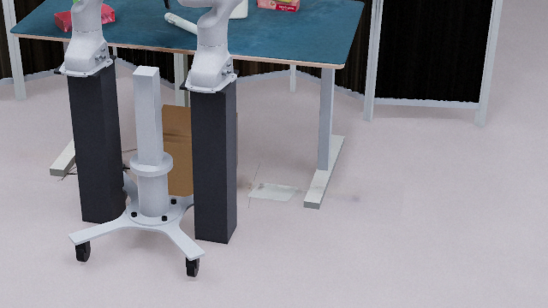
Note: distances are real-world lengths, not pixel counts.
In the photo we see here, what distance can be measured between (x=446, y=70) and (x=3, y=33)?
7.394 feet

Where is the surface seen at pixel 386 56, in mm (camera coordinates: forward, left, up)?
(4524, -559, 487)

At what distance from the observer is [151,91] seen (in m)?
3.399

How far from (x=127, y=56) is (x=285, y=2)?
4.159 ft

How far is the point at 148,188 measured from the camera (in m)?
3.596

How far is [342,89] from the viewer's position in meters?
4.743

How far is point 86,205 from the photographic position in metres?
3.812

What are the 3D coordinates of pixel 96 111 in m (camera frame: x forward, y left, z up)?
(3.570, 0.696, 0.166)

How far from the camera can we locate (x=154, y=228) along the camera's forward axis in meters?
3.612

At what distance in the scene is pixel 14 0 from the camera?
460.4 centimetres

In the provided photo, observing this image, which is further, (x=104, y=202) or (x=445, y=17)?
(x=445, y=17)

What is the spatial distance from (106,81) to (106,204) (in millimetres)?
542

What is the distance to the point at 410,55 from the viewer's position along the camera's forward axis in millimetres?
4514

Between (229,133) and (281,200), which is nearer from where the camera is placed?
(229,133)

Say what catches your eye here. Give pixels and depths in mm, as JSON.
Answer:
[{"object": "long white cylinder", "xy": [173, 17], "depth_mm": 3867}, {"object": "flat pale sheet", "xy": [286, 193], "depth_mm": 4069}, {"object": "pink toothpaste box", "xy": [265, 3], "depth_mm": 4066}]

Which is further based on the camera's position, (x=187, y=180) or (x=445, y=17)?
(x=445, y=17)

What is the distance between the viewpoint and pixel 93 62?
3.448 m

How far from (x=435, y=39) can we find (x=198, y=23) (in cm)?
156.6
